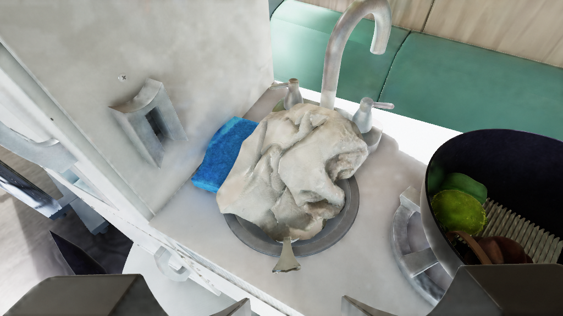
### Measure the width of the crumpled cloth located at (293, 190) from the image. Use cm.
My estimate is 14.1 centimetres.

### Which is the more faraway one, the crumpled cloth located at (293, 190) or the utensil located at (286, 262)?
I'd go with the crumpled cloth.

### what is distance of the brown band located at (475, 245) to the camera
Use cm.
It's roughly 20.6 centimetres from the lens.

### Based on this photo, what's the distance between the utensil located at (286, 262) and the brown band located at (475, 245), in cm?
Close to 14.7 centimetres.

